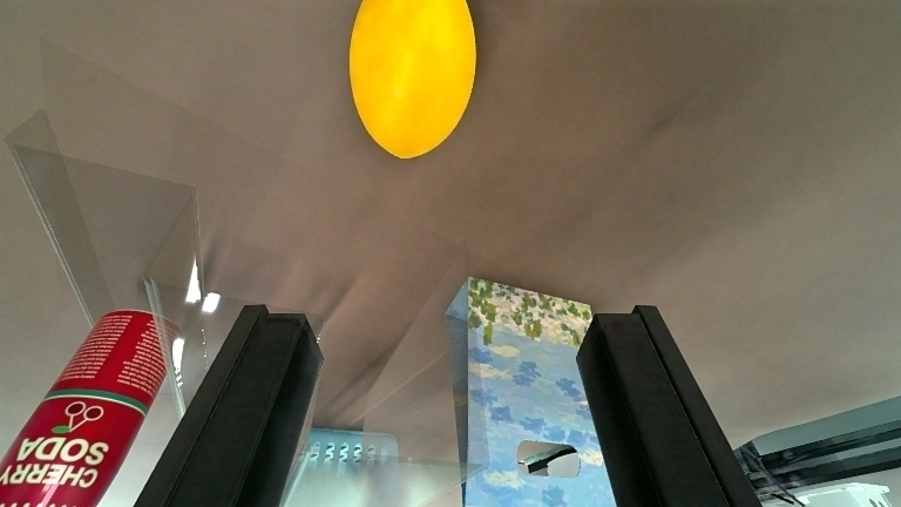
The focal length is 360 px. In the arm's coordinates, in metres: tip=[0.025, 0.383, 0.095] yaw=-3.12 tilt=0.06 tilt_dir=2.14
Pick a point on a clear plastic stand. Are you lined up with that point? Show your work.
Clear plastic stand: pixel (137, 227)
Going straight down, the gripper lands at: (443, 139)
Gap right in the picture ≈ -0.179 m
Gap up in the picture ≈ -0.057 m
Picture right, in the arm's axes = (cos(yaw), sin(yaw)) = (cos(-3.12), sin(-3.12)) = (-1.000, -0.022)
Picture up, in the arm's axes = (-sin(yaw), cos(yaw)) = (0.022, -1.000)
Move = gap right × picture right + gap up × picture up = -0.179 × (-1.000, -0.022) + (-0.057) × (0.022, -1.000) = (0.178, 0.061) m
New position = tip + move = (0.025, 0.383) + (0.178, 0.061) = (0.203, 0.444) m
Distance to move = √(0.178² + 0.061²) = 0.188 m
Lined up (within 0.02 m)? 0.188 ≥ 0.02, so no
